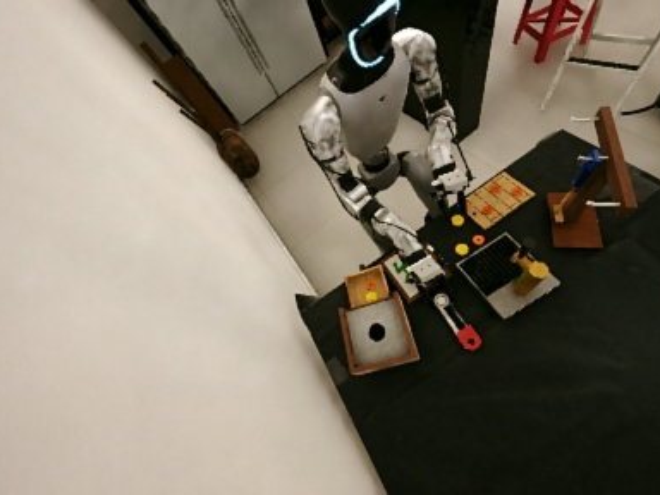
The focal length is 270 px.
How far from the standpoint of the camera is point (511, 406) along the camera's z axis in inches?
19.99

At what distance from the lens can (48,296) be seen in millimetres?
286

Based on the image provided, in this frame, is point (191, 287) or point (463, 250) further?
point (463, 250)

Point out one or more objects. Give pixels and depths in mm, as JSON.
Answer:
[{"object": "board", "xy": [487, 198], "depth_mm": 698}, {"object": "hook rail", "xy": [569, 231], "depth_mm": 583}, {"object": "beer tap", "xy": [531, 284], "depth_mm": 487}, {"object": "wooden box", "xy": [356, 344], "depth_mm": 605}]

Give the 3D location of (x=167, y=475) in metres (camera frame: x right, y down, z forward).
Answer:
(-0.143, 0.205, 0.257)

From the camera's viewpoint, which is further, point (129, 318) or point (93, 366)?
point (129, 318)

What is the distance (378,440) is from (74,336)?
1.839 ft

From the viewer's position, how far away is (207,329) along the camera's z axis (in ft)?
1.517

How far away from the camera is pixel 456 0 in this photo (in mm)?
1093

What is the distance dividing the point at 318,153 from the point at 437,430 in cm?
65.2

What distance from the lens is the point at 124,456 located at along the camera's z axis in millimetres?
241

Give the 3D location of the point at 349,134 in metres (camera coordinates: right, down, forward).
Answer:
(0.057, -0.282, 0.668)

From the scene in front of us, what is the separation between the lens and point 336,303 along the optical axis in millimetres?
740

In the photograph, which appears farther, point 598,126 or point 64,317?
point 598,126

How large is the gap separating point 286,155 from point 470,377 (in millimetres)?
2090

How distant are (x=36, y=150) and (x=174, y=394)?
40.7cm

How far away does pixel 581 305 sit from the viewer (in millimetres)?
530

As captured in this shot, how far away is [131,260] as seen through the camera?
1.401 ft
